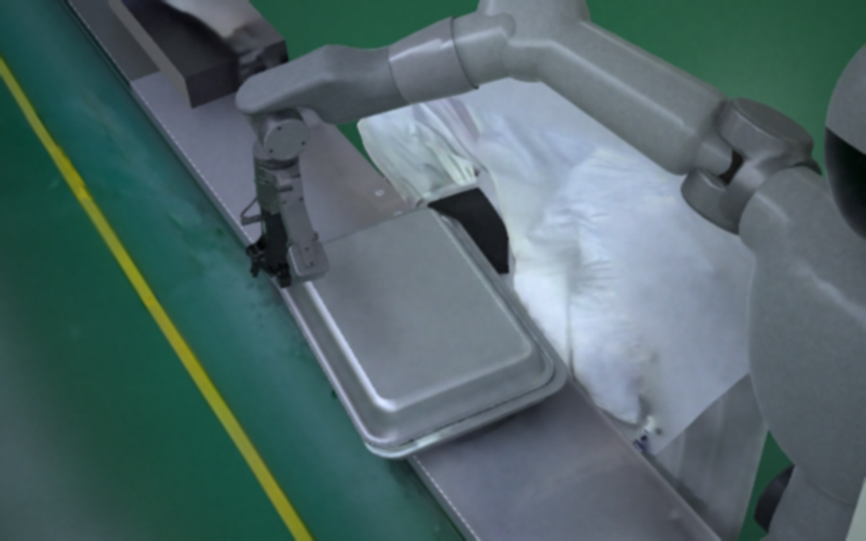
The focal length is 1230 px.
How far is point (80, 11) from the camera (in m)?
2.302
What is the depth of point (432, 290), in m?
1.607
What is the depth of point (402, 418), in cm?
148.6
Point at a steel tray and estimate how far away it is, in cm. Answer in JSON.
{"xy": [414, 272], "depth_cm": 163.2}
